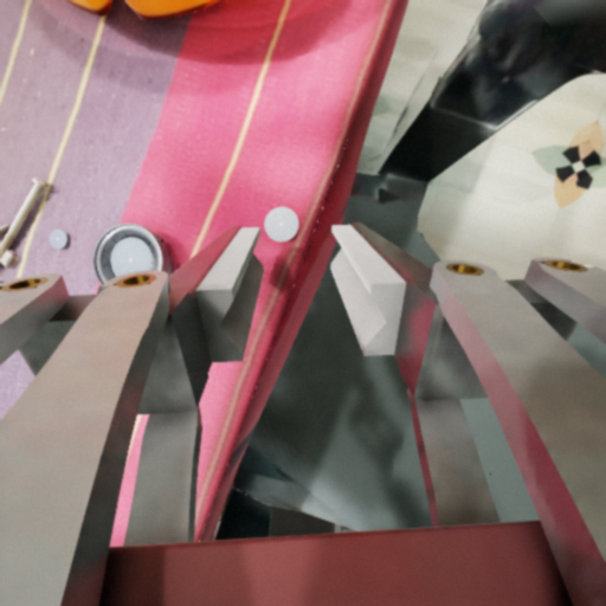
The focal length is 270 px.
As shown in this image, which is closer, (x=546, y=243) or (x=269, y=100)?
(x=269, y=100)

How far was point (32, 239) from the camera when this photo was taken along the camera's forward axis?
145 mm

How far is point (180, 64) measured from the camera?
0.13 metres

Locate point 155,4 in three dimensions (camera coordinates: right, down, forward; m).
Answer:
(-0.067, -0.135, 0.123)

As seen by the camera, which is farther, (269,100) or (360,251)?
(269,100)

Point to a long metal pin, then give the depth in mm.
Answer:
[15,225], 141 mm

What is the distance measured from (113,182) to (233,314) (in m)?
0.12

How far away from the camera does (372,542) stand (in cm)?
1.8

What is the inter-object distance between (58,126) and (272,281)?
0.14 meters

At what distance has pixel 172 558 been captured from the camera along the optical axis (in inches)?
0.67

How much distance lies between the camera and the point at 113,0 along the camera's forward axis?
0.445 ft

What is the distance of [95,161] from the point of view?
14.0 centimetres

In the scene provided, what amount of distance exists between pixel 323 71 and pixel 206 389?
0.16m

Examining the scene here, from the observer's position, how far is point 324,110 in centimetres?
12.6

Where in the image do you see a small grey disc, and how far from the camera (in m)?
(283, 229), 0.129 m

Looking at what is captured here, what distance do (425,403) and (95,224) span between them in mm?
170

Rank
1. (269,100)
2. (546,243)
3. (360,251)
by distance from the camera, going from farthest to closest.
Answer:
(546,243), (269,100), (360,251)

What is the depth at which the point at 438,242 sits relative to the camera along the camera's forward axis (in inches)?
29.01

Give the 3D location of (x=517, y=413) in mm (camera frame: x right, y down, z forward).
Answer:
(17, 9, 22)
